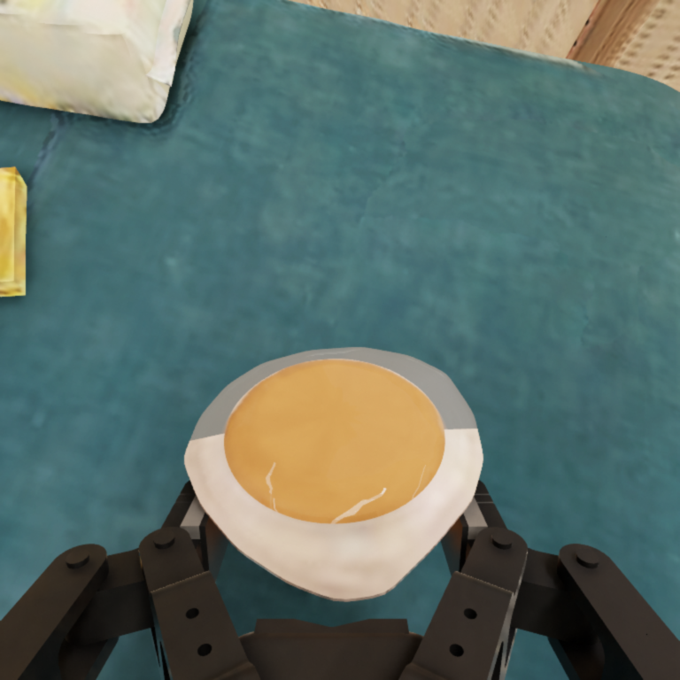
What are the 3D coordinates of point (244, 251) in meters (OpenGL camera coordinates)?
(-0.055, 0.051, -0.281)

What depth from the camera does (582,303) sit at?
28.7 cm

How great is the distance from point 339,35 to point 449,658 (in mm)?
382

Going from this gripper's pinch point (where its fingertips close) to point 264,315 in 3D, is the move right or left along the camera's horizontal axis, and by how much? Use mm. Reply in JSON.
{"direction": "left", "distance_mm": 40}

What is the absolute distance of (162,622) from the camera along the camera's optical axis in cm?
9.1

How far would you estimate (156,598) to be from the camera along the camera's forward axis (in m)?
0.096

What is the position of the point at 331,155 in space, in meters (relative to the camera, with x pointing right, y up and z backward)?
(-0.005, 0.118, -0.311)

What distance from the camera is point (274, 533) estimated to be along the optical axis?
4.85 inches

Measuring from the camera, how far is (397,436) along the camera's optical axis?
142 mm

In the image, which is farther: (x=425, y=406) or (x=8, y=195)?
(x=8, y=195)

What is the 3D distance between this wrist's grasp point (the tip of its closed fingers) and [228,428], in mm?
42

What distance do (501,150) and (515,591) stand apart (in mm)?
292

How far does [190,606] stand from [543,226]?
0.950ft

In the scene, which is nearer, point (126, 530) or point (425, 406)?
point (425, 406)

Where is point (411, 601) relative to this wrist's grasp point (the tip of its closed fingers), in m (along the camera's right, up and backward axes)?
(0.035, -0.072, -0.059)

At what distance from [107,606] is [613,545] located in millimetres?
231

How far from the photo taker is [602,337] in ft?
0.918

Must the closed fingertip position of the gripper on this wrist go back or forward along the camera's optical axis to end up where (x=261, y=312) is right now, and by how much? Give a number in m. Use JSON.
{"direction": "forward", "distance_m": 0.104}

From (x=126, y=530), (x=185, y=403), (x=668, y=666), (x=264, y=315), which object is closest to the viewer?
(x=668, y=666)

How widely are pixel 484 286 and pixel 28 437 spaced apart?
255mm

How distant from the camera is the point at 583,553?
4.47 inches

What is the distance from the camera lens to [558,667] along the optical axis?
8.63 inches

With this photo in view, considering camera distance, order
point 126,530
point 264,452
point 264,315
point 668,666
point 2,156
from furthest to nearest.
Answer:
point 2,156 → point 264,315 → point 126,530 → point 264,452 → point 668,666

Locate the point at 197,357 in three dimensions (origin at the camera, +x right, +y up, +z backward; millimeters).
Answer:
(-75, -9, -257)

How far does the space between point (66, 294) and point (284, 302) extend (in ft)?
0.387

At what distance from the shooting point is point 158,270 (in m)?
0.273
